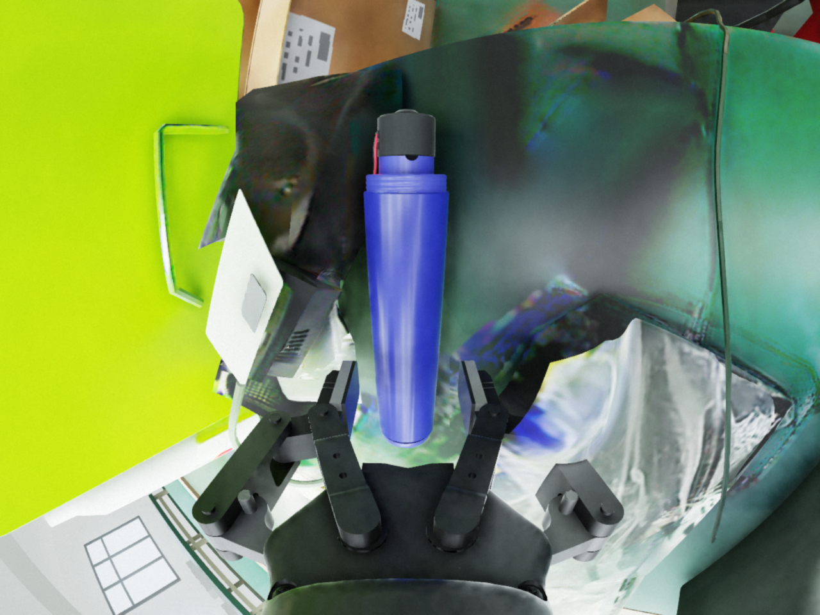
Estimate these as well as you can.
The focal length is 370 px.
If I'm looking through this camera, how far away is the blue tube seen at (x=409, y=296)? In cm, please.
16.6 cm.
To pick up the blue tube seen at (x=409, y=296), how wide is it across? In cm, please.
3.6 cm.
